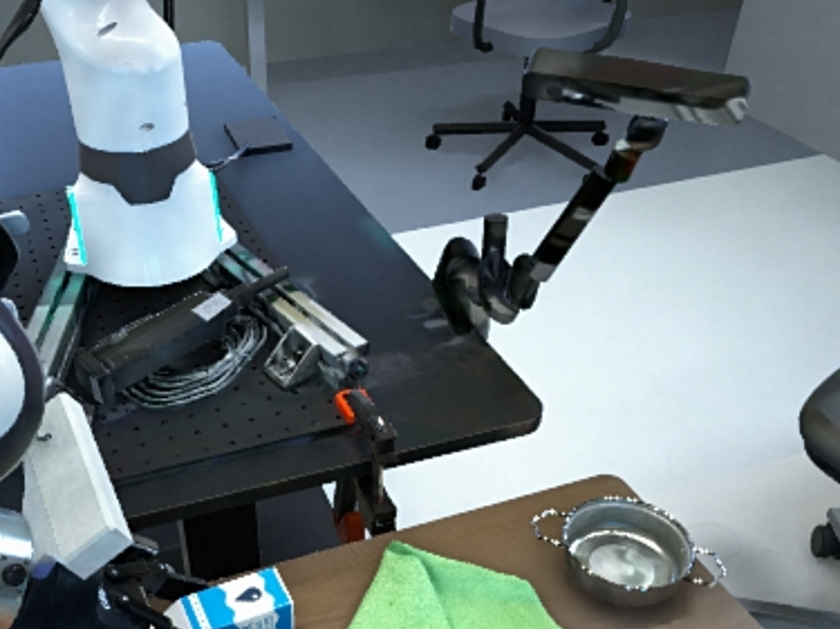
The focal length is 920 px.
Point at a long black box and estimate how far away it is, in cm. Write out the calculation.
Pixel: (200, 323)
Endpoints: (174, 304), (215, 393)
Size in pixels = √((215 - 174)² + (393 - 304)²) = 98 px
Physical size ≈ 9.5 cm
Depth = focal length · physical size / size in pixels = 920 · 9.5 / 98 = 89.2 cm
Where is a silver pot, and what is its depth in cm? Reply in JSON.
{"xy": [650, 560], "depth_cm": 73.9}
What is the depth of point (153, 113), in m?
0.853
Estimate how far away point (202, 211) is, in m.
0.951
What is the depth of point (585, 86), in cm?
75.1
